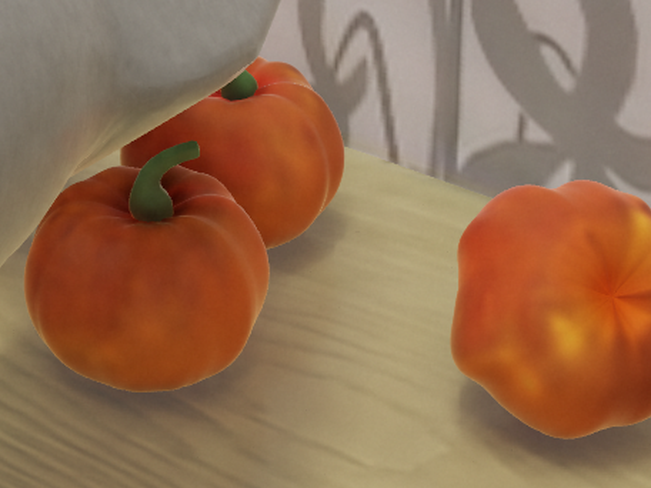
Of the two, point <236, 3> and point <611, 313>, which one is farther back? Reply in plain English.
Point <611, 313> lies farther out.
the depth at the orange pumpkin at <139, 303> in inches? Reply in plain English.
Looks like 26.2 in.
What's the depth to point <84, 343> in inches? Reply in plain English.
That's 26.6 in.
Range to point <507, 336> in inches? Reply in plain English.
25.7 in, roughly.
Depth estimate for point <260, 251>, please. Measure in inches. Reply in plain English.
About 27.5 in from the camera.
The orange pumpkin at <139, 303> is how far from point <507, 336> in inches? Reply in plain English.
4.6 in or so.
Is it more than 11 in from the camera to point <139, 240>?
yes
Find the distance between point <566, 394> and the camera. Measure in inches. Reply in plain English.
Roughly 25.7 in from the viewpoint.
